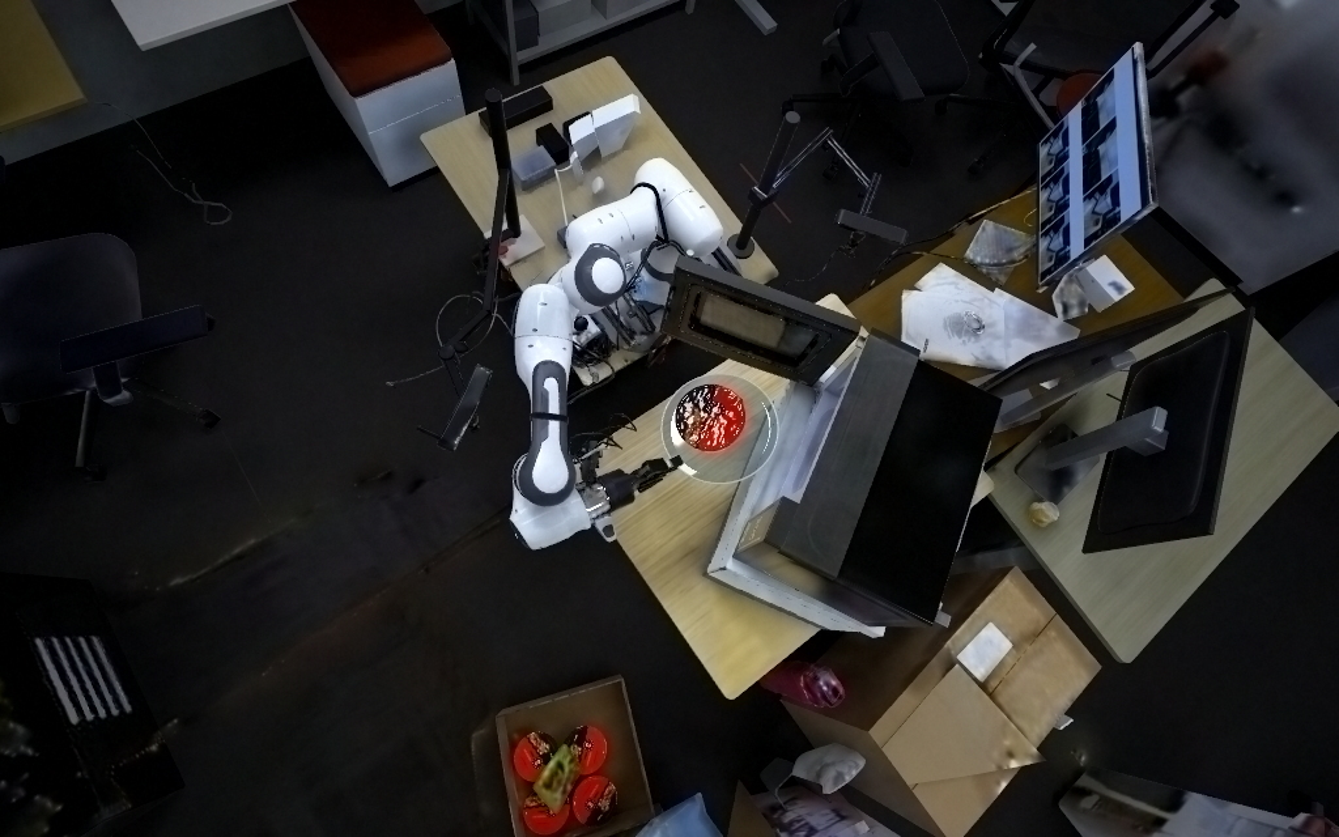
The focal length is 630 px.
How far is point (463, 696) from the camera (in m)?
2.07
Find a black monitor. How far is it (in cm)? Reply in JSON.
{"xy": [1015, 383], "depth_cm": 145.0}
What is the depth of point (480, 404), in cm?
238.5
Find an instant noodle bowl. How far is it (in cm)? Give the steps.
Location: (711, 408)
Opposite edges: (674, 418), (745, 418)
Apparent size = 745 - 674 = 71 px
Real size: about 14.0 cm
Depth = focal length * real size / apparent size = 630 * 14.0 / 71 = 124.2 cm
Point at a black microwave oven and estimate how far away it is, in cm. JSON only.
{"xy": [880, 519], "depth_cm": 101.9}
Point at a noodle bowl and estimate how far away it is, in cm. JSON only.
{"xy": [532, 744], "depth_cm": 198.5}
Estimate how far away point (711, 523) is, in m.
1.55
